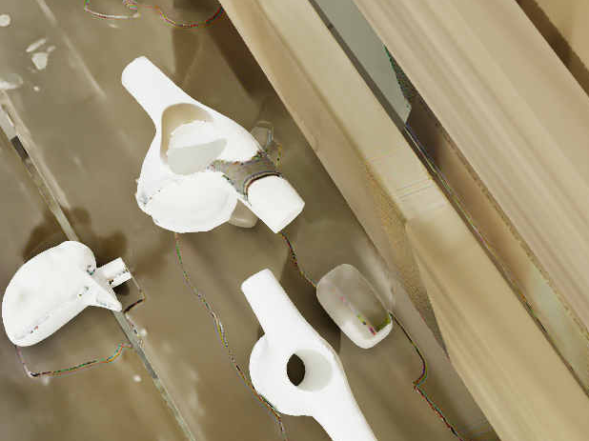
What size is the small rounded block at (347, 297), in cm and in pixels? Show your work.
Real span ≈ 6.6 cm
Opposite edges: (328, 273), (381, 339)
Span in the image = sqrt((381 - 328)^2 + (339 - 273)^2) = 85 px
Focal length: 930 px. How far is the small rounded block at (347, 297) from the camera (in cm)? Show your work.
Depth = focal length * real span / span in the image = 930 * 6.6 / 85 = 72.2 cm
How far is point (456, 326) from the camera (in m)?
0.628
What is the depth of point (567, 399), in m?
0.593
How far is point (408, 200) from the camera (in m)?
0.625
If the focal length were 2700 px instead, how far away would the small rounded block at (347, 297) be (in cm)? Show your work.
Depth = focal length * real span / span in the image = 2700 * 6.6 / 85 = 209.6 cm
